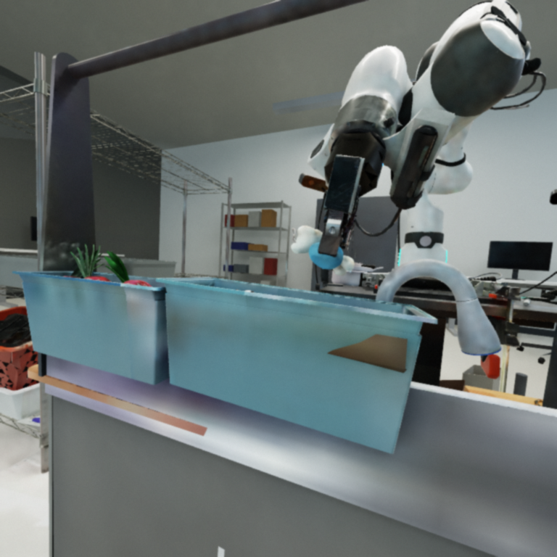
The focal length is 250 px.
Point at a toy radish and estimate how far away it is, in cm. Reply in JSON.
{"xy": [117, 264], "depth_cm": 35.1}
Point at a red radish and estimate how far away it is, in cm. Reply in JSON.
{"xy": [83, 272], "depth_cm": 38.1}
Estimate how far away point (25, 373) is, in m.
0.914
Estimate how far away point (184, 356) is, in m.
0.272
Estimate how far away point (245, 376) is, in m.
0.248
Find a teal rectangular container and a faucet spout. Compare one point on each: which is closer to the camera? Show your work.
Teal rectangular container: at (278, 331), depth ≈ 23.1 cm
Faucet spout: at (476, 334), depth ≈ 25.8 cm
Comparison: 23.1 < 25.8
Answer: teal rectangular container
